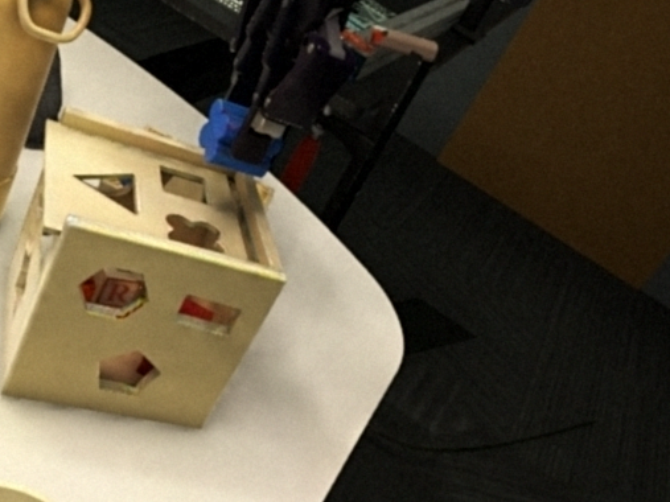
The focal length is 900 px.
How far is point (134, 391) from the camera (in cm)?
60.5
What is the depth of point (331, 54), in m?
0.493
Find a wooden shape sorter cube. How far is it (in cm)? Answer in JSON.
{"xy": [134, 226], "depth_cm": 55.5}
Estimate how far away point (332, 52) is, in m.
0.495
